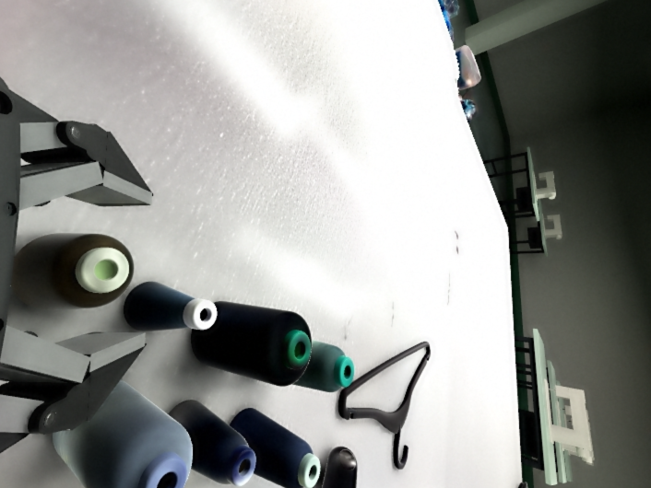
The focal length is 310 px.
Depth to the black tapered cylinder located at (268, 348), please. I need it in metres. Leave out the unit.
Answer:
0.23
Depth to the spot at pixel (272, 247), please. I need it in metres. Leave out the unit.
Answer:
0.39
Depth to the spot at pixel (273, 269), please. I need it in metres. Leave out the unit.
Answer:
0.39
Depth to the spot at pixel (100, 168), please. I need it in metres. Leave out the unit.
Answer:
0.10
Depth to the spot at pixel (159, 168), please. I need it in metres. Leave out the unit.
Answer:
0.27
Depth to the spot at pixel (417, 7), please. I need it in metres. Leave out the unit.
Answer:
1.02
